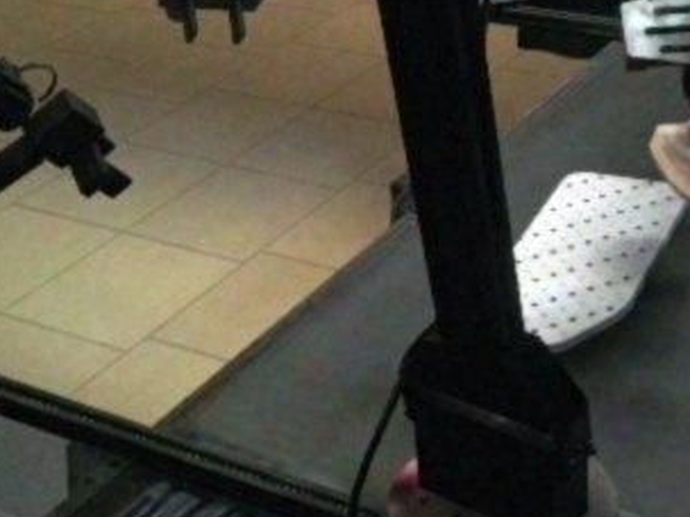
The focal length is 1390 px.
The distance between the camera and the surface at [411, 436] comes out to 38.1 in.
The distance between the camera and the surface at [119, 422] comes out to 38.7 in.
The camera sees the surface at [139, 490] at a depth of 37.3 in.
